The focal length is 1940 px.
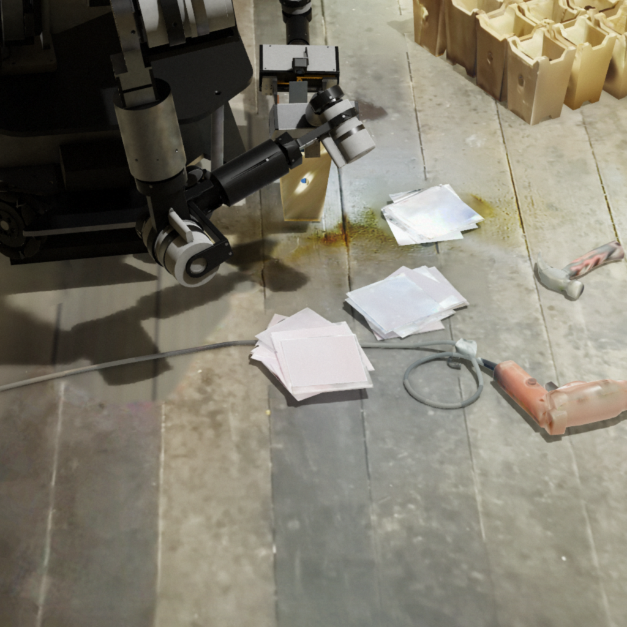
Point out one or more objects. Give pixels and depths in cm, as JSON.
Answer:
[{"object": "red electric drill", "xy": [582, 405], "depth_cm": 296.0}, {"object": "tan box", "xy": [528, 63], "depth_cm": 363.6}]

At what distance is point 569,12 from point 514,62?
0.20m

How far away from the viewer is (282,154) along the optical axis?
302.7cm

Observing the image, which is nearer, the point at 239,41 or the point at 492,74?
the point at 239,41

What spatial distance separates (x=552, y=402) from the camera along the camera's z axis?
2960mm

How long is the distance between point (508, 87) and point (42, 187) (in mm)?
991

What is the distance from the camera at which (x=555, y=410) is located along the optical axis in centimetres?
295.2

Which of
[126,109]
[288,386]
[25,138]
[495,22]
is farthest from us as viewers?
[495,22]

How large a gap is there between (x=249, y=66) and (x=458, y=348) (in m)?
0.58

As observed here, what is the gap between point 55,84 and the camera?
3.12m

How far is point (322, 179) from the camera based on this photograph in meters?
3.36

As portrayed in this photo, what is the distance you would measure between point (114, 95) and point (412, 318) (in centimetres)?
66.1

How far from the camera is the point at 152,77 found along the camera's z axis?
2.76m

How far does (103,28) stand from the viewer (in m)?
3.27

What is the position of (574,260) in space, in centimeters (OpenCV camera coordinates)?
(44.6, -9.0, 331.3)

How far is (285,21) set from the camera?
11.769ft

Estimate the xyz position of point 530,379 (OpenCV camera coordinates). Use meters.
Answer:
(0.338, 0.103, 3.017)

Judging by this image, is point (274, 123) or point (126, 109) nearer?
point (126, 109)
